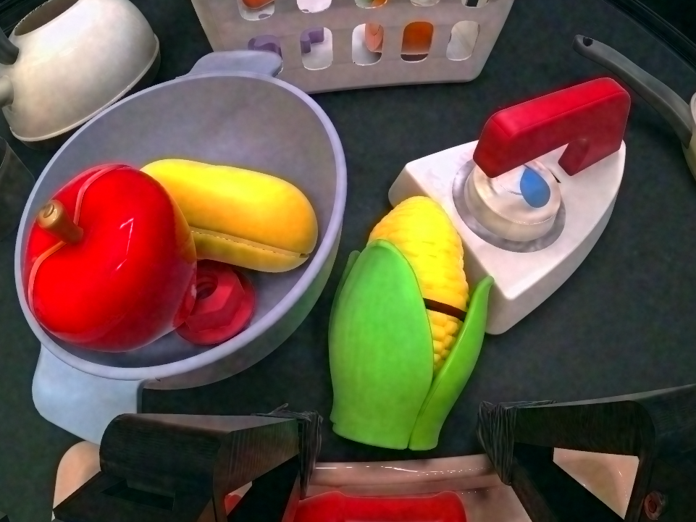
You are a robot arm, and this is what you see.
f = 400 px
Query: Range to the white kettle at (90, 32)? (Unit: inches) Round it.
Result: 7 in.
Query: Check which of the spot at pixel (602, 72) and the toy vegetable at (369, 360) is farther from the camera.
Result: The spot at pixel (602, 72).
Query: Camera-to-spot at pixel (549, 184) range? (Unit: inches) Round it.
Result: 5 in.
